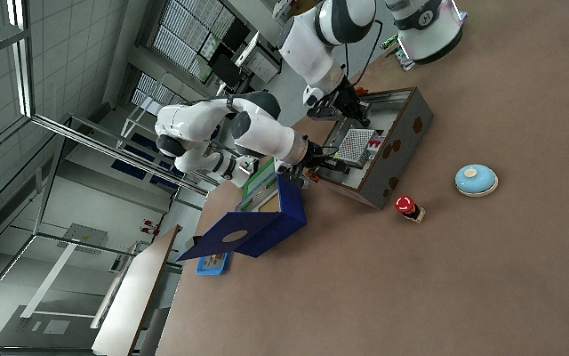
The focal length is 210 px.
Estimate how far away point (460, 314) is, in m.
0.37
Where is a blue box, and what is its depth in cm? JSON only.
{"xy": [252, 222], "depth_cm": 65.1}
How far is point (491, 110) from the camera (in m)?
0.48
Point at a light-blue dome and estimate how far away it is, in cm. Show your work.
Pixel: (488, 181)
Edges: (476, 164), (476, 196)
Span in the image = 196 - 164 = 32 px
Physical span ≈ 6.4 cm
Distance = focal length · physical span / span in the image = 210 · 6.4 / 32 = 42.0 cm
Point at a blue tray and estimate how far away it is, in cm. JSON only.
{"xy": [224, 264], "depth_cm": 103.1}
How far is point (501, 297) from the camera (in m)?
0.35
